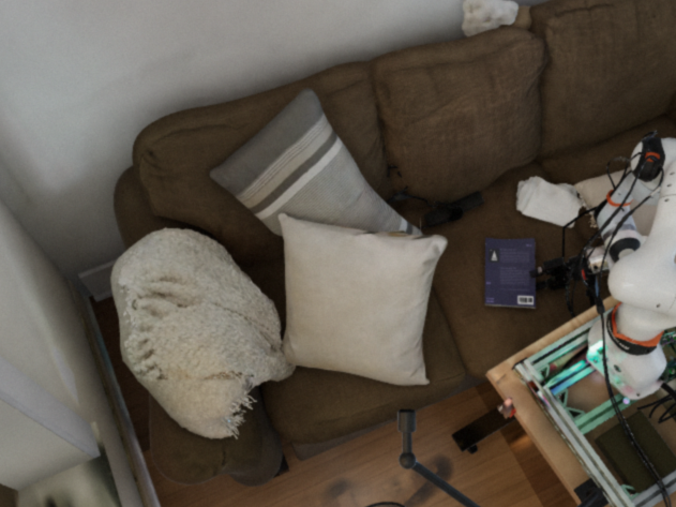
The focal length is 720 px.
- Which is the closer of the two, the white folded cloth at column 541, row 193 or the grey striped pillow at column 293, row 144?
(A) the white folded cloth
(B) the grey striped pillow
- (B)
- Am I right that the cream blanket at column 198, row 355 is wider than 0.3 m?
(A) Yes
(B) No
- (A)
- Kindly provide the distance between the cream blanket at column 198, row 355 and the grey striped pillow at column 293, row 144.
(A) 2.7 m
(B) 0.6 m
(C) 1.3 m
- (B)
